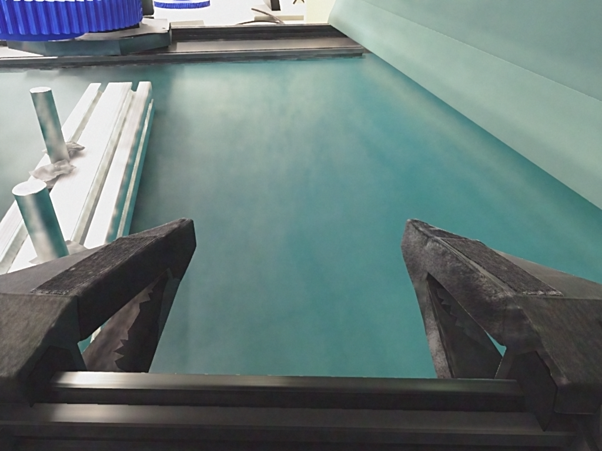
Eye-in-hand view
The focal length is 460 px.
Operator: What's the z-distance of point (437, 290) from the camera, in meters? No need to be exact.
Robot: 0.13 m
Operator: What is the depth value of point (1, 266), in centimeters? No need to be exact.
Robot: 23 cm
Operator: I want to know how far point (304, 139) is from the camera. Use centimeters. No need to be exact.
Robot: 43 cm
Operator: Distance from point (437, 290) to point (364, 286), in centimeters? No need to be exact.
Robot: 12 cm
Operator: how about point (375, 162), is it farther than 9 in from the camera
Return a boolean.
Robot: True
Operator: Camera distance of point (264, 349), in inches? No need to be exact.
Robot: 9 in
